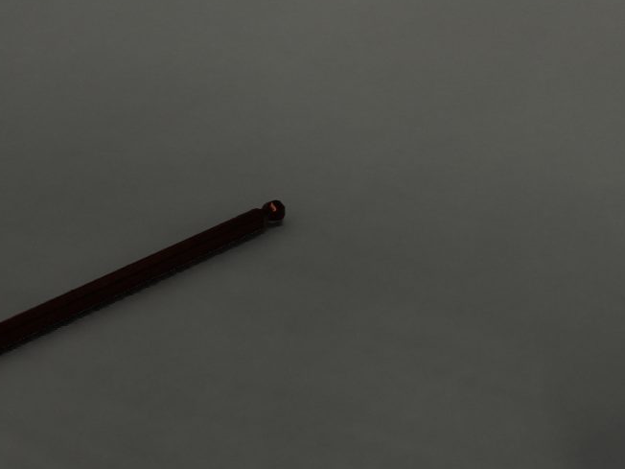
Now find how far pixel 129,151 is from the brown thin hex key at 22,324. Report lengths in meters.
0.117

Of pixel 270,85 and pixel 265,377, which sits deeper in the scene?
pixel 270,85

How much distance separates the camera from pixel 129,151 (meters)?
0.588

